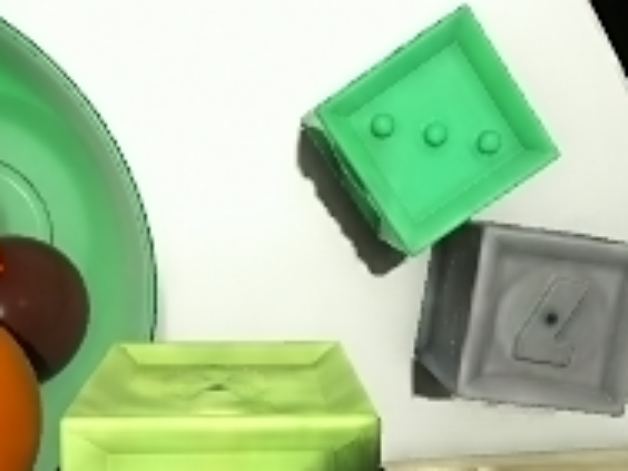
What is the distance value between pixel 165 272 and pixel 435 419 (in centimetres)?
11.8

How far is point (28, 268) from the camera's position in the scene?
0.736ft

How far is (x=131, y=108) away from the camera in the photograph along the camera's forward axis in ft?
0.89

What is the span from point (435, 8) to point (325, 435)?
0.640ft

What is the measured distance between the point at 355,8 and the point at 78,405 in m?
0.19

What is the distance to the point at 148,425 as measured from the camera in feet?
0.40

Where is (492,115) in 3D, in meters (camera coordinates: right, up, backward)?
(0.052, 0.035, -0.236)

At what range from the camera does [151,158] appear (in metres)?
0.27

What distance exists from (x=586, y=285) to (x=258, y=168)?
117 millimetres

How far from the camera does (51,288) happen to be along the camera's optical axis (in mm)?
227

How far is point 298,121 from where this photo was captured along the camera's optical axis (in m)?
0.28

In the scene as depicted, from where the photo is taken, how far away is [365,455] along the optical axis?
0.418 feet

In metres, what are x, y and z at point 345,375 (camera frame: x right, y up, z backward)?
(0.006, -0.028, -0.152)

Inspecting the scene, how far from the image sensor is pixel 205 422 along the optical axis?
0.407 feet

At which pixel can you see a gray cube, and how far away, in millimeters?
(532, 345), 242 millimeters
